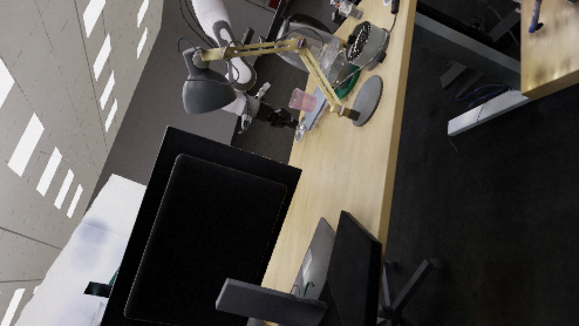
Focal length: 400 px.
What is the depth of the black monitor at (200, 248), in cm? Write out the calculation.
Physical span ≈ 48.9 cm
Opposite edges: (132, 226), (324, 290)
Span in the image = √((324 − 132)² + (290 − 226)²) = 202 px
Depth = focal length × physical span ÷ span in the image = 400 × 48.9 ÷ 202 = 96.8 cm
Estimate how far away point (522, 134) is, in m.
1.57
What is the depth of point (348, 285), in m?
0.82
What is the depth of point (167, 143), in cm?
91.0
